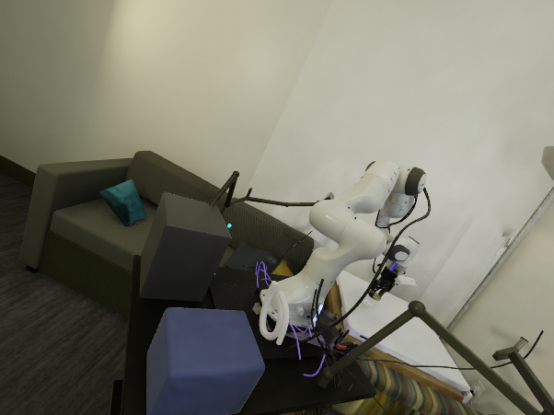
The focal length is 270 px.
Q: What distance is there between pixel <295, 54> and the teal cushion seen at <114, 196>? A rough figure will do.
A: 1.4 m
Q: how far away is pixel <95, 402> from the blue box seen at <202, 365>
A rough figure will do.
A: 1.0 m
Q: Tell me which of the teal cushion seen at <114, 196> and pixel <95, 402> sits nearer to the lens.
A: Pixel <95, 402>
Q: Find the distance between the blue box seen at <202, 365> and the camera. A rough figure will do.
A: 0.5 m
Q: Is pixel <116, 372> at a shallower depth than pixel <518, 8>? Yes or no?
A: Yes
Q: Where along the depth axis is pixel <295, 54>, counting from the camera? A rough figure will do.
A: 1.7 m
